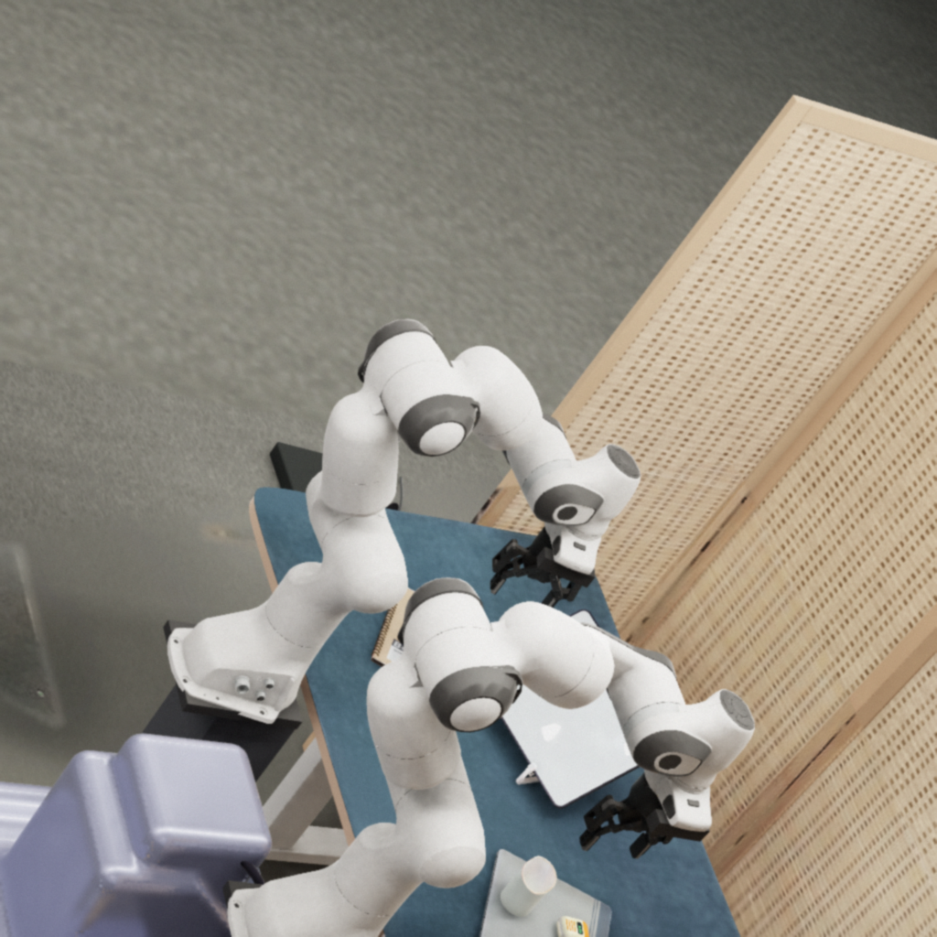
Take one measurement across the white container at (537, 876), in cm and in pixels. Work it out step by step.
Actual size ≈ 9.8 cm
Opposite edges: (507, 909), (550, 863)
Size in the image = √((550 − 507)² + (909 − 863)²) = 63 px
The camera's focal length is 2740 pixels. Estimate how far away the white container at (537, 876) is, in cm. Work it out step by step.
Distance = focal length × actual size / size in the image = 2740 × 9.8 / 63 = 426.2 cm
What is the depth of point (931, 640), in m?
4.75
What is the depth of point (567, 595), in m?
4.41
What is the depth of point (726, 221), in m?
4.59
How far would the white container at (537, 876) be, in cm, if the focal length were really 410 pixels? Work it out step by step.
Distance = focal length × actual size / size in the image = 410 × 9.8 / 63 = 63.8 cm
